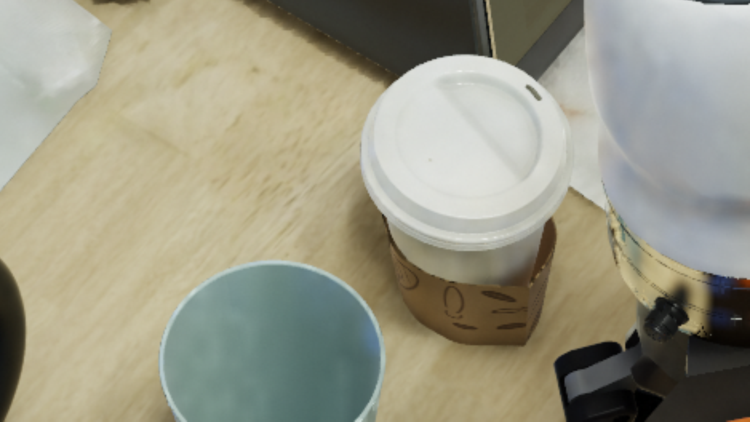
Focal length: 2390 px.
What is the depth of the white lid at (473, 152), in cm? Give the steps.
Physical size ~ 9.0 cm
Opposite edges: (359, 152), (573, 152)
Size in pixels = 573 - 359 = 214 px
Depth = focal length * physical size / size in pixels = 2390 * 9.0 / 214 = 100.5 cm
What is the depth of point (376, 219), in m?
1.118
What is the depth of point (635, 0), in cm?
59.6
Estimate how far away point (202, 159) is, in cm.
114.0
